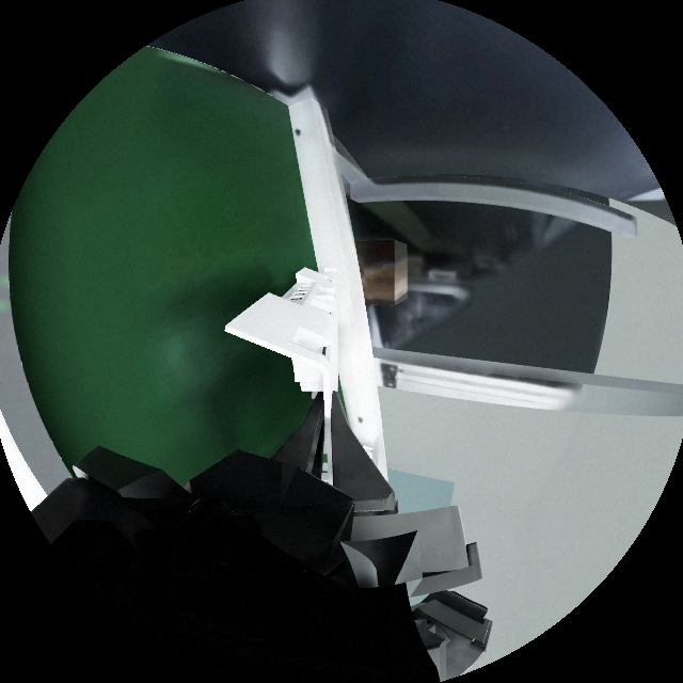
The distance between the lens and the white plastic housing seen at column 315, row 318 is 5.6 in.
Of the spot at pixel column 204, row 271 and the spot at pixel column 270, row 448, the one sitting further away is the spot at pixel column 270, row 448.
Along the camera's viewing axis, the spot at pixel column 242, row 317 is 4.1 in out.
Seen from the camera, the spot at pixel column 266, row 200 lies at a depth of 9.5 in.
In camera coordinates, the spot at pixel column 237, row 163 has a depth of 7.8 in.
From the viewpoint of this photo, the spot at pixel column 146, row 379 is 5.3 in away.
